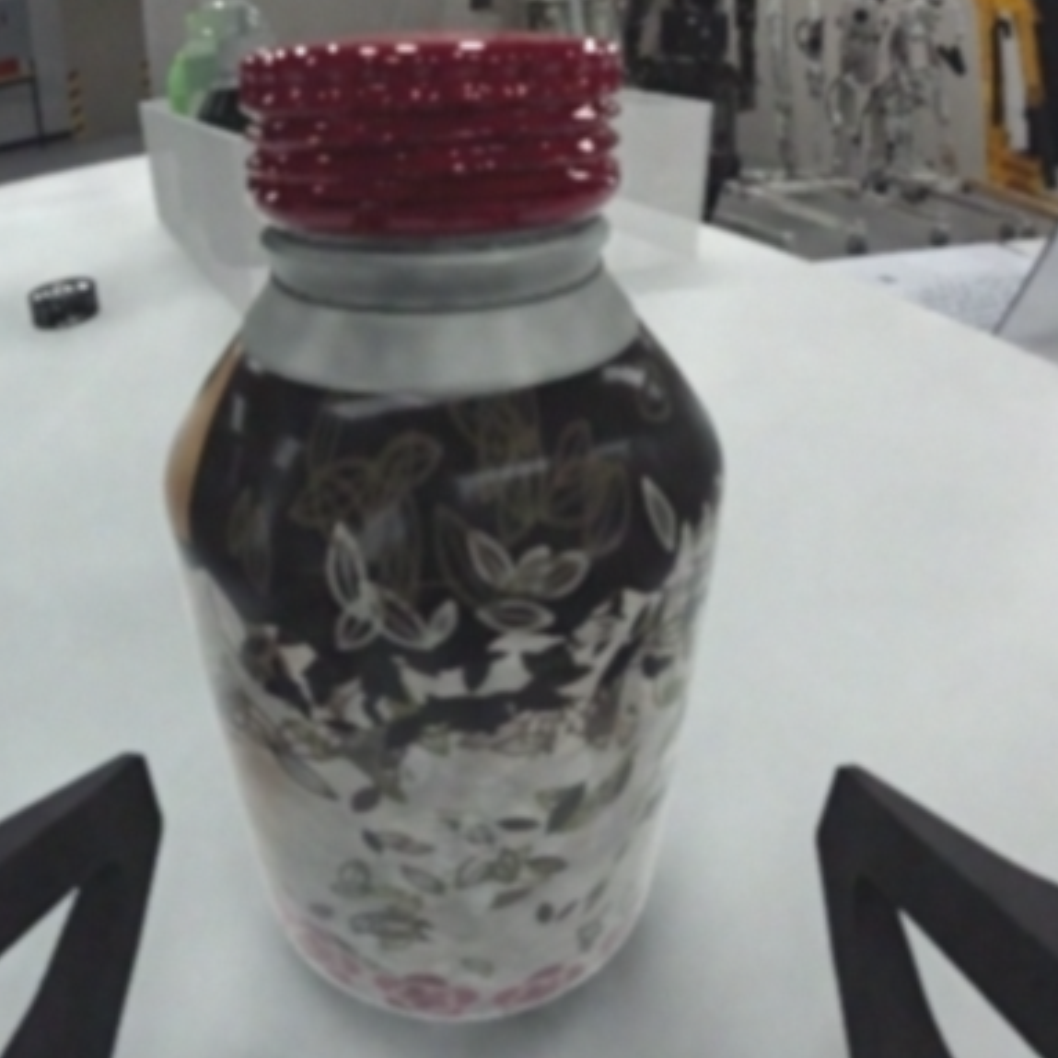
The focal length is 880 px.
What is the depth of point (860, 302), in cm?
42.6
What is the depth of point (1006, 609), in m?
0.21
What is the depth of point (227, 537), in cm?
8.1
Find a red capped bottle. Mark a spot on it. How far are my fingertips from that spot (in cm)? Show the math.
Where the fingertips would meet: pixel (488, 808), depth ≈ 10.9 cm
Red capped bottle: pixel (415, 462), depth ≈ 7.6 cm
Forward = object depth - fingertip depth = 7.6 - 10.9 = -3.3 cm
Right of the fingertips ≈ -0.8 cm
Down from the fingertips ≈ -4.2 cm
Straight-line distance = √(forward² + right² + down²) = √((-3.3)² + (-0.8)² + (-4.2)²) = 5.4 cm
